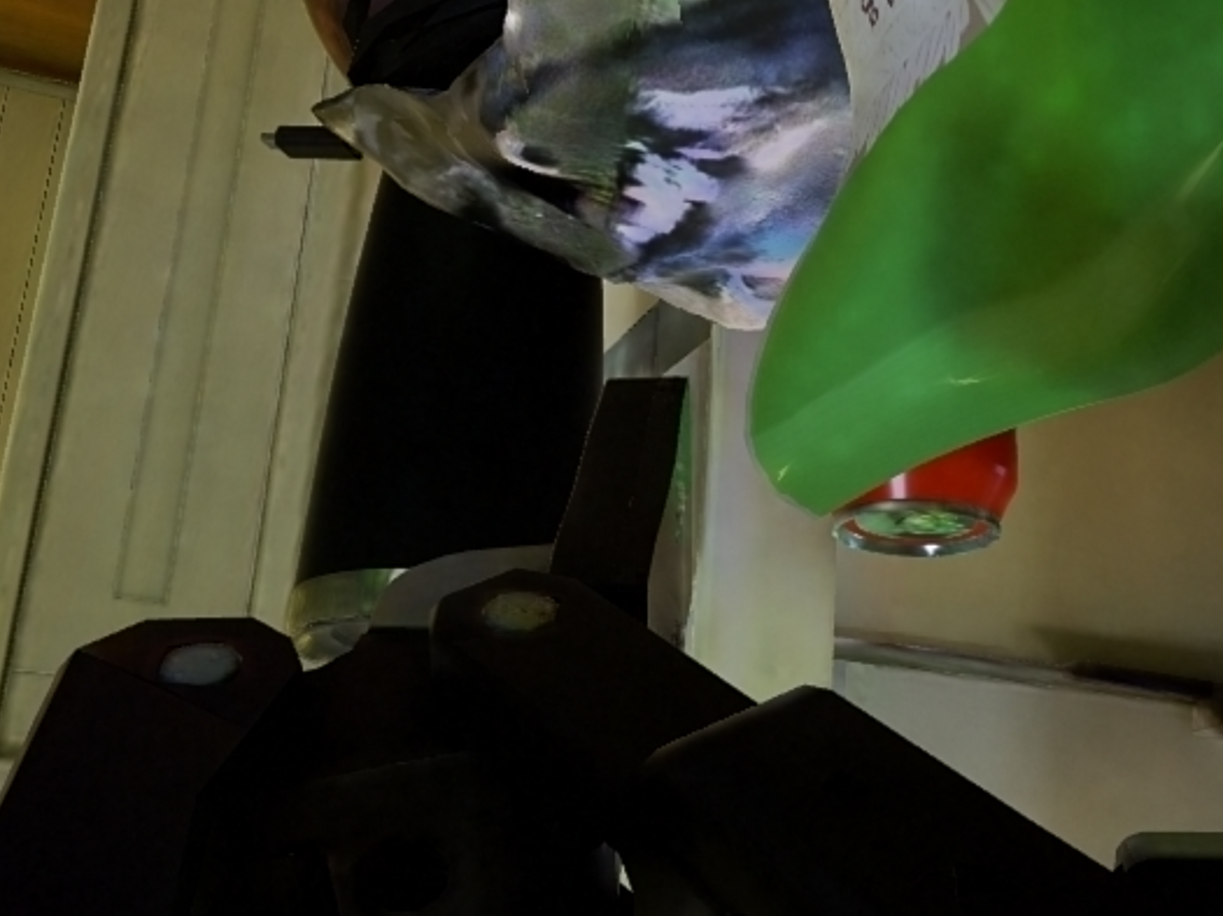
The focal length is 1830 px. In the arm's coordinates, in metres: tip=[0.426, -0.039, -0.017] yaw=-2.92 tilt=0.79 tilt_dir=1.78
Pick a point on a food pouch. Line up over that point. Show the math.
Food pouch: at (1056, 92)
Where the gripper would land: (1140, 237)
Gap right in the picture ≈ -0.007 m
Gap up in the picture ≈ 0.000 m
Picture right, in the arm's axes = (cos(yaw), sin(yaw)) = (cos(-2.92), sin(-2.92)) = (-0.976, -0.220)
Picture up, in the arm's axes = (-sin(yaw), cos(yaw)) = (0.220, -0.976)
Move = gap right · picture right + gap up · picture up = -0.007 · (-0.976, -0.220) + 0.000 · (0.220, -0.976) = (0.007, 0.002) m
New position = tip + move = (0.426, -0.039) + (0.007, 0.002) = (0.433, -0.037) m
Distance to move = √(0.007² + 0.002²) = 0.007 m
Lined up to begin with (within 0.02 m)? 0.007 < 0.02, so yes
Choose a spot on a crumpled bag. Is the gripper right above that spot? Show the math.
Crumpled bag: at (653, 40)
Where the gripper would land: (1140, 237)
Gap right in the picture ≈ -0.068 m
Gap up in the picture ≈ -0.206 m (measured in the arm's xy plane; from this camera angle, the point appears above the landing spot)
Picture right, in the arm's axes = (cos(yaw), sin(yaw)) = (cos(-2.92), sin(-2.92)) = (-0.976, -0.220)
Picture up, in the arm's axes = (-sin(yaw), cos(yaw)) = (0.220, -0.976)
Move = gap right · picture right + gap up · picture up = -0.068 · (-0.976, -0.220) + (-0.206) · (0.220, -0.976) = (0.021, 0.216) m
New position = tip + move = (0.426, -0.039) + (0.021, 0.216) = (0.447, 0.177) m
Distance to move = √(0.021² + 0.216²) = 0.217 m
Lined up (within 0.02 m)? 0.217 ≥ 0.02, so no
